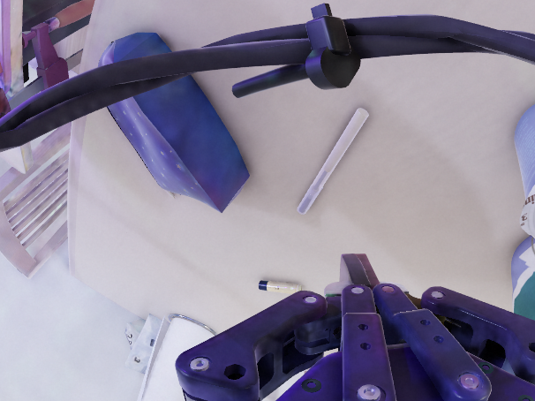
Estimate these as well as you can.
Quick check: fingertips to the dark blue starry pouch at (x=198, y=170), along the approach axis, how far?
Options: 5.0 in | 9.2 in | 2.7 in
5.0 in

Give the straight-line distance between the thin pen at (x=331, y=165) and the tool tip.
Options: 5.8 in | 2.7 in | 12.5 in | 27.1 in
5.8 in

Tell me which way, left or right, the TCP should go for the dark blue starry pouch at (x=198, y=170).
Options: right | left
left

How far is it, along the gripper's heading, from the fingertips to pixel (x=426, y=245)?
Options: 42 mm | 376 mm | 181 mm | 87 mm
181 mm

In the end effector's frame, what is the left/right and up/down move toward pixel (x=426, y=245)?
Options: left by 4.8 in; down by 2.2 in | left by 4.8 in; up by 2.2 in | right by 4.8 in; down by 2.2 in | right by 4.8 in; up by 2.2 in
right by 4.8 in; down by 2.2 in

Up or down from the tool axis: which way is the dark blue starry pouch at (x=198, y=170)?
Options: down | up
up

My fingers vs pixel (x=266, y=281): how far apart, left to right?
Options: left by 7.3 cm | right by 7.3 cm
left by 7.3 cm

